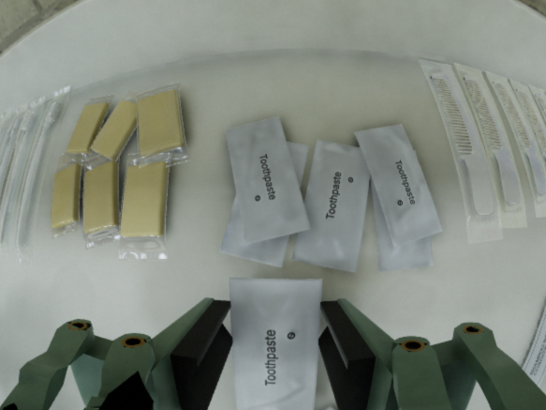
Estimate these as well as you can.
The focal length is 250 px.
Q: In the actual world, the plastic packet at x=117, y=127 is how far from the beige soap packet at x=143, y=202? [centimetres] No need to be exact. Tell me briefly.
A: My estimate is 8 centimeters.
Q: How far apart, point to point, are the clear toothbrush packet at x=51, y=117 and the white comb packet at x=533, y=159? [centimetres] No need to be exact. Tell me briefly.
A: Roughly 50 centimeters in a straight line.
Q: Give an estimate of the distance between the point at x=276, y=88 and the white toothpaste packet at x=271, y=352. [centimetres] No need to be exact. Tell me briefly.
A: Estimated: 18 centimeters.
